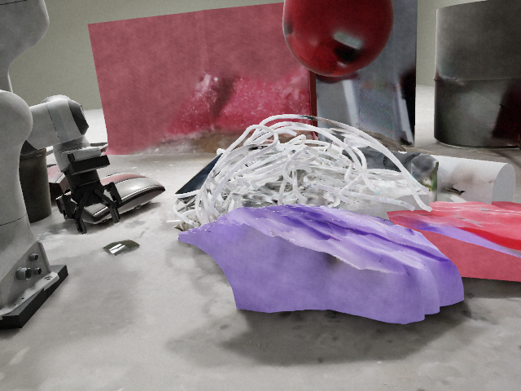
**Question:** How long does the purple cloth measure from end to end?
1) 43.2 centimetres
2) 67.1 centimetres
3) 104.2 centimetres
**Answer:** 1) 43.2 centimetres

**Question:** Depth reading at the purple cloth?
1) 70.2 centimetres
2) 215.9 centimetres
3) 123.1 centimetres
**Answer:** 1) 70.2 centimetres

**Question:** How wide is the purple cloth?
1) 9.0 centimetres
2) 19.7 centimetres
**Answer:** 2) 19.7 centimetres

